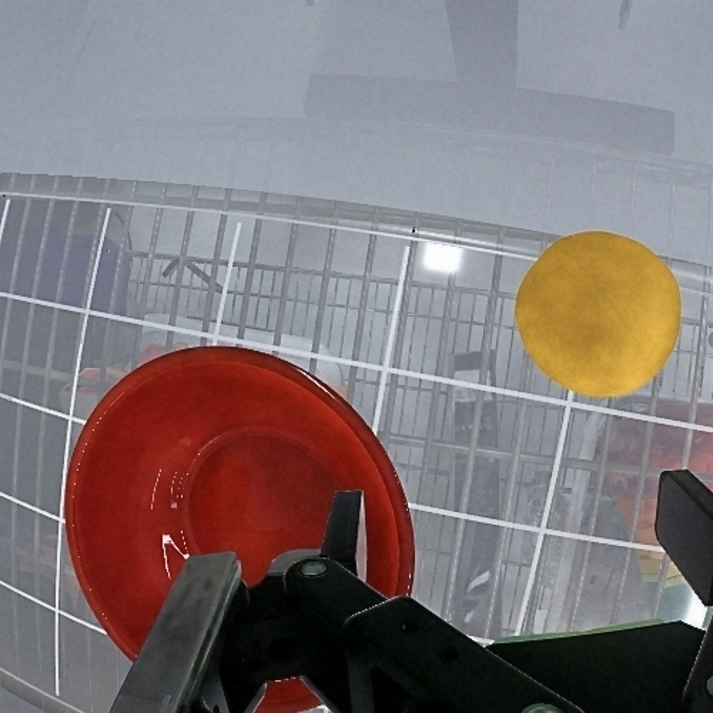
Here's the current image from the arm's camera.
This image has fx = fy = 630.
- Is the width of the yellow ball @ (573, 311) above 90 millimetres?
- no
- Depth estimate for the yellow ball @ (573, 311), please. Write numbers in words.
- two hundred sixteen millimetres
